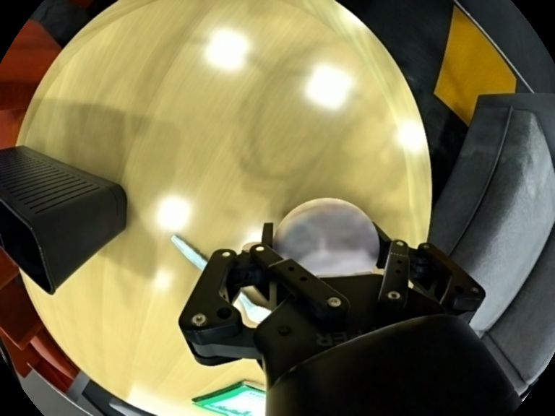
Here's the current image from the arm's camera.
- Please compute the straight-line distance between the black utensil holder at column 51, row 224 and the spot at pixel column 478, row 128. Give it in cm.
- roughly 93.2 cm
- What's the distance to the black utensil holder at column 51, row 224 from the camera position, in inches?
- roughly 3.3 in
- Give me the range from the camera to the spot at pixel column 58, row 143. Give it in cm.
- roughly 15.3 cm
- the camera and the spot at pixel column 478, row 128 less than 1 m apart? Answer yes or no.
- yes
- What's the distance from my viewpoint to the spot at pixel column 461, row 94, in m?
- roughly 0.605 m
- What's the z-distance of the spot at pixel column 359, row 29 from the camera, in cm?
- roughly 13.0 cm
